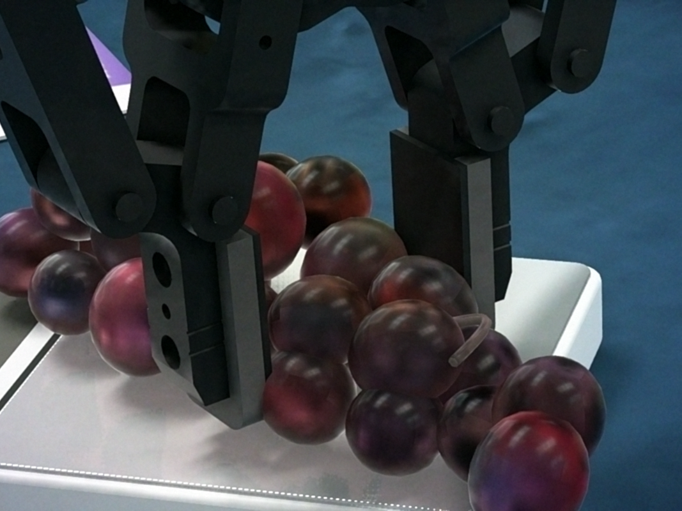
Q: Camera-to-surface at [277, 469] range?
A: Roughly 513 mm.
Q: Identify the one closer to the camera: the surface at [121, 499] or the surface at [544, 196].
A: The surface at [121, 499].
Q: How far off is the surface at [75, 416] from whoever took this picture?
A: Roughly 534 mm.
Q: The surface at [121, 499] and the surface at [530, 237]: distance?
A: Roughly 153 mm.
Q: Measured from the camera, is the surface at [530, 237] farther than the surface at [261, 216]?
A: Yes.
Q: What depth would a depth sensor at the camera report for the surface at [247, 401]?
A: Roughly 505 mm.
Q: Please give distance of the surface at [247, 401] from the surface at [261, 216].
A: Roughly 38 mm.
